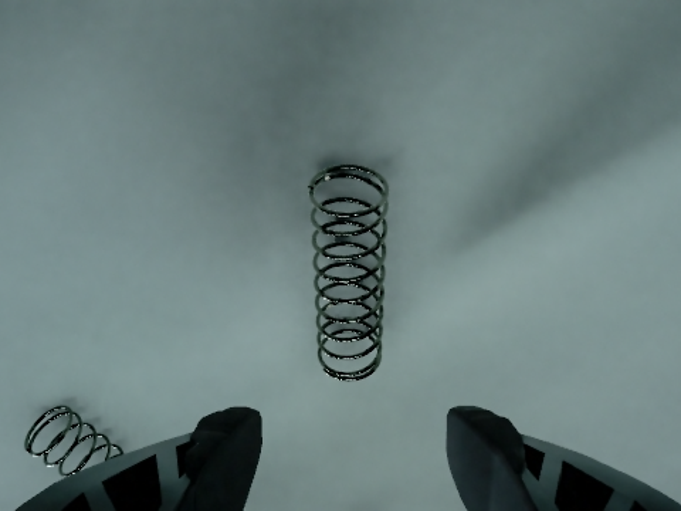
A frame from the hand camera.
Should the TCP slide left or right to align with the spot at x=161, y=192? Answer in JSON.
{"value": "left"}
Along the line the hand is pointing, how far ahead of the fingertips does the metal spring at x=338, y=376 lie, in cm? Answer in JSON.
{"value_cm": 4}
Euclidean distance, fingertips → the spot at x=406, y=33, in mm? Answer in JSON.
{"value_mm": 74}
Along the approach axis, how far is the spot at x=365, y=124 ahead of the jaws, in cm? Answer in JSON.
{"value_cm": 2}
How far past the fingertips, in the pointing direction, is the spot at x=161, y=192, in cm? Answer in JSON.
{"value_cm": 3}
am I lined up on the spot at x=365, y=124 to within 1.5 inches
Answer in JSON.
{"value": false}
